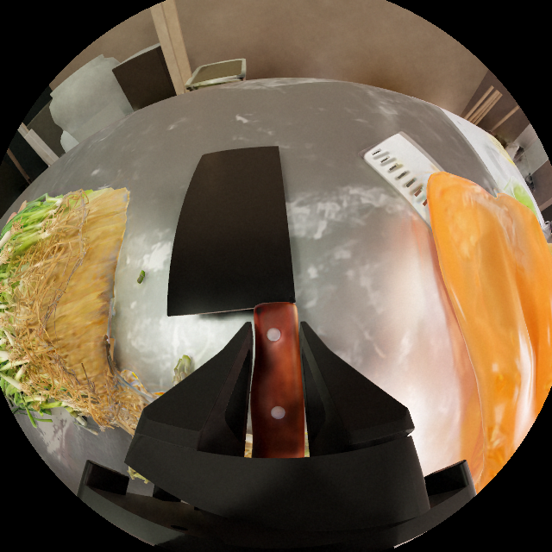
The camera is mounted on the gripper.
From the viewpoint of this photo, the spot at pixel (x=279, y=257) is 13.4 centimeters away.
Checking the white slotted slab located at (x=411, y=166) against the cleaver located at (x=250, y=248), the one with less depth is the cleaver.
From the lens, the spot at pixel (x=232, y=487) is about 2.5 centimeters away.
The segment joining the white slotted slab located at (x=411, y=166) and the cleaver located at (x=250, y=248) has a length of 21.8 centimeters.
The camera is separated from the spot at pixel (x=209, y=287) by 12.6 centimeters.
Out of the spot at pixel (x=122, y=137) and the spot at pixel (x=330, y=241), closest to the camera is the spot at pixel (x=330, y=241).
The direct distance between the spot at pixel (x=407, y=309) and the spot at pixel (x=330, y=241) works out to 8.8 centimeters.
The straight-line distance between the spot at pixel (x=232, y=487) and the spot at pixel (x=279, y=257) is 12.3 centimeters.
